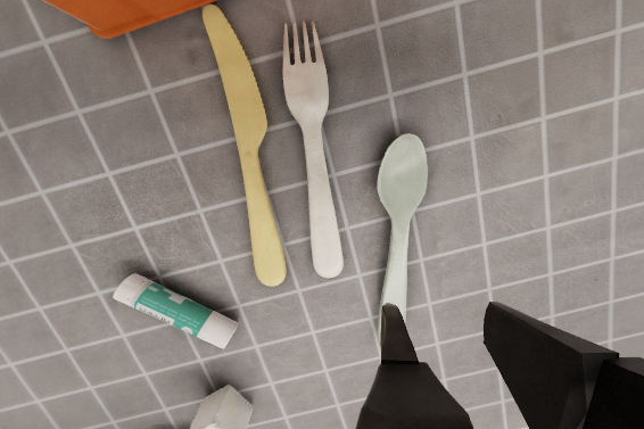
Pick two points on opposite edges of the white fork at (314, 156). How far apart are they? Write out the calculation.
Real size ≈ 13.5 cm
Edge pixels: (303, 63), (330, 277)
Apparent size = √((330 - 303)² + (277 - 63)²) = 216 px
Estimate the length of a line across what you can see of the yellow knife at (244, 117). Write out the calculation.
Real size ≈ 16.8 cm
Edge pixels: (222, 12), (279, 284)
Apparent size = √((279 - 222)² + (284 - 12)²) = 278 px
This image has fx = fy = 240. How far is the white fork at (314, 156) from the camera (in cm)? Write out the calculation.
Depth = focal length · real size / apparent size = 240 · 13.5 / 216 = 15.0 cm
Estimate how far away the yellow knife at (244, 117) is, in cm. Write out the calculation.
Depth = focal length · real size / apparent size = 240 · 16.8 / 278 = 14.5 cm
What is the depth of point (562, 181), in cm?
17.0
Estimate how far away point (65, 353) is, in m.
0.192
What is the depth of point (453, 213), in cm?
17.4
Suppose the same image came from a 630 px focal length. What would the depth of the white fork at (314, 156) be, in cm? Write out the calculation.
Depth = focal length · real size / apparent size = 630 · 13.5 / 216 = 39.4 cm
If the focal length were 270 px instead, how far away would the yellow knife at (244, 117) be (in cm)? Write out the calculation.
Depth = focal length · real size / apparent size = 270 · 16.8 / 278 = 16.3 cm
